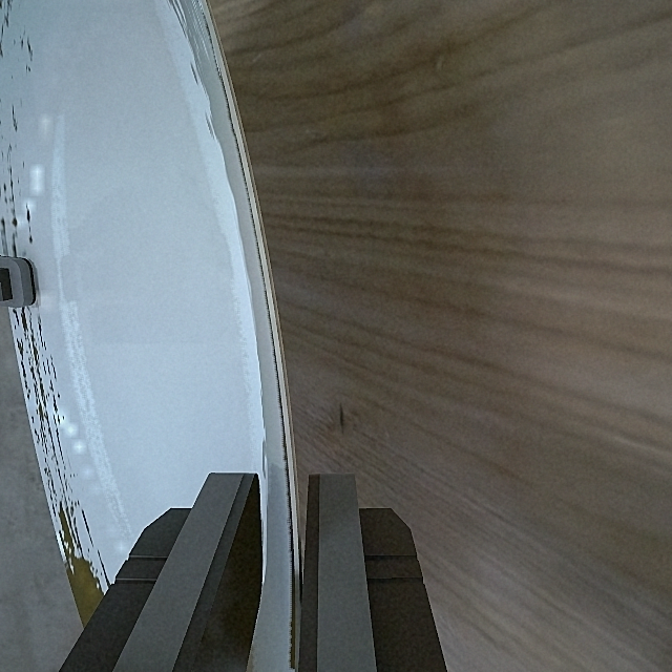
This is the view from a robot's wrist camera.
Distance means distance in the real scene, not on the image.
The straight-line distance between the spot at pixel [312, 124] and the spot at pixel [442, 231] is 7.7 centimetres.
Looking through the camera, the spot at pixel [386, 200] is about 17.6 centimetres away.
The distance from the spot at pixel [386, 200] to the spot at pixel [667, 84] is 8.6 centimetres.
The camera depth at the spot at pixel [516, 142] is 13.4 centimetres.
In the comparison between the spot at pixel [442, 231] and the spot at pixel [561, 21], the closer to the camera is the spot at pixel [561, 21].
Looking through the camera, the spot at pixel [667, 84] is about 10.5 centimetres away.
